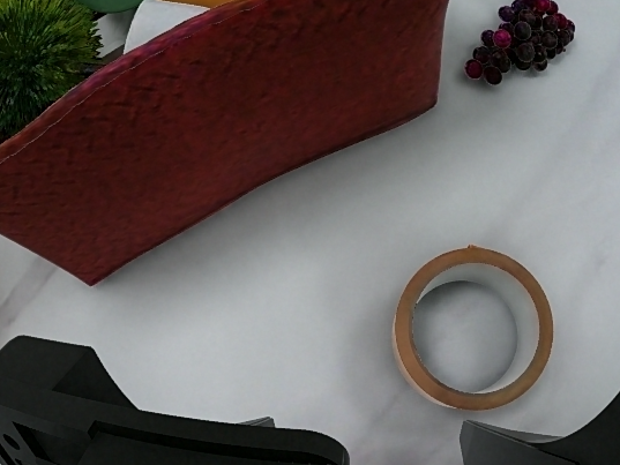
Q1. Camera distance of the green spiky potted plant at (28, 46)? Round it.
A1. Roughly 20 centimeters.

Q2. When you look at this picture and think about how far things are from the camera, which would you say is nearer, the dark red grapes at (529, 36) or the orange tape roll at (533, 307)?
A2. The orange tape roll.

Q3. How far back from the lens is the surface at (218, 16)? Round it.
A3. Roughly 16 centimeters.

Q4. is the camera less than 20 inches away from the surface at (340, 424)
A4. Yes.

